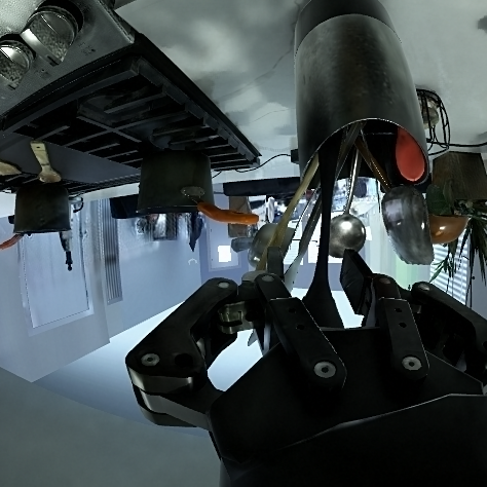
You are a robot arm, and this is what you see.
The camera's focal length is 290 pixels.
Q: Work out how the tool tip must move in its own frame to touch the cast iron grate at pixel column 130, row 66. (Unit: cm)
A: left: 15.6 centimetres / up: 14.9 centimetres / forward: 12.9 centimetres
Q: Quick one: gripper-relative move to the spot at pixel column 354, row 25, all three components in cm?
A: right: 3.7 centimetres / up: 15.7 centimetres / forward: 5.3 centimetres
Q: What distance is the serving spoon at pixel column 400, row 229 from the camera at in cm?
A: 30.3 centimetres
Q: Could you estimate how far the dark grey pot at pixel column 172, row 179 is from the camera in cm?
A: 52.2 centimetres
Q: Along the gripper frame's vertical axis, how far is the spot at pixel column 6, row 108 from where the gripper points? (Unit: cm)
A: up: 14.7 centimetres
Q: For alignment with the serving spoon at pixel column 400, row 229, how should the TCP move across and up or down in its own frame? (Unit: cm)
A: right: 12.6 centimetres / down: 2.5 centimetres
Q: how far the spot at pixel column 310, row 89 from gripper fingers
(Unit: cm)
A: 12.5 centimetres
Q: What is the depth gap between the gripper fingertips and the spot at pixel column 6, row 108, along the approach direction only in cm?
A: 16.0 centimetres
